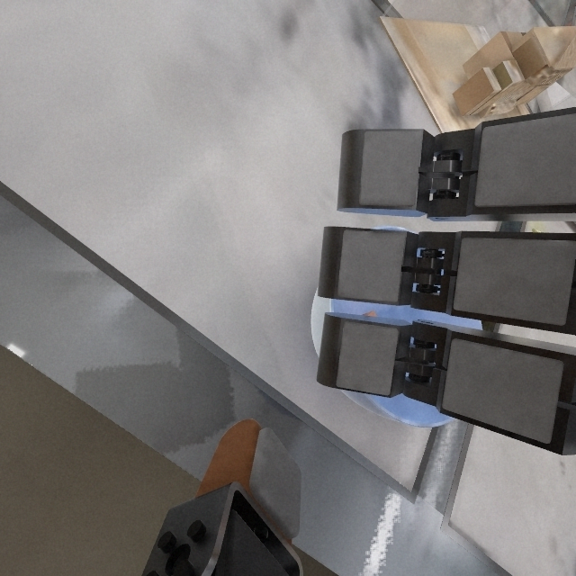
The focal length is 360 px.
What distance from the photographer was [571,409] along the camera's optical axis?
0.109 metres

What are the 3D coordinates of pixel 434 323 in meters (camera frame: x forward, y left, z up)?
(0.148, -0.060, -0.015)

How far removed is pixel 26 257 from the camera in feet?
0.747

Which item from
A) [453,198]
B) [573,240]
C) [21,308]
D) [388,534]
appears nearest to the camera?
[573,240]

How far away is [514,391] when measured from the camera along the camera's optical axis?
116 mm

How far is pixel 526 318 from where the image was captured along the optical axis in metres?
0.115

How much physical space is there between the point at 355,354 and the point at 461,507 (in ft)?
0.945

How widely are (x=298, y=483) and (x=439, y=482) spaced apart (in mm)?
274

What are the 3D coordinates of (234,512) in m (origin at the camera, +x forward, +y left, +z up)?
(0.087, 0.013, -0.055)

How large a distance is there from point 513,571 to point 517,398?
0.343 meters

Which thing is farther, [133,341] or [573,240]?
[133,341]

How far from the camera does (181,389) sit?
24.7 cm

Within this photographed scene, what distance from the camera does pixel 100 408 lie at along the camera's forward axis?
0.730 ft

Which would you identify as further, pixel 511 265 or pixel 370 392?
pixel 370 392

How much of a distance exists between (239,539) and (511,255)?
115 millimetres

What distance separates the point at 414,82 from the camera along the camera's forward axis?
1.629 ft

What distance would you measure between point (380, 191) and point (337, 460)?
0.232m

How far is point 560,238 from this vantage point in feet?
0.366

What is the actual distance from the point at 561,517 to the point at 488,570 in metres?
0.129

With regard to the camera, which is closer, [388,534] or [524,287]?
[524,287]

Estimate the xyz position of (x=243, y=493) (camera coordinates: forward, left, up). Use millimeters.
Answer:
(91, 11, -53)

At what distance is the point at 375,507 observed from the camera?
0.288 meters

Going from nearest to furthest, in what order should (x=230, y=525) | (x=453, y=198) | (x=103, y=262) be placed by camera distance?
1. (x=230, y=525)
2. (x=453, y=198)
3. (x=103, y=262)
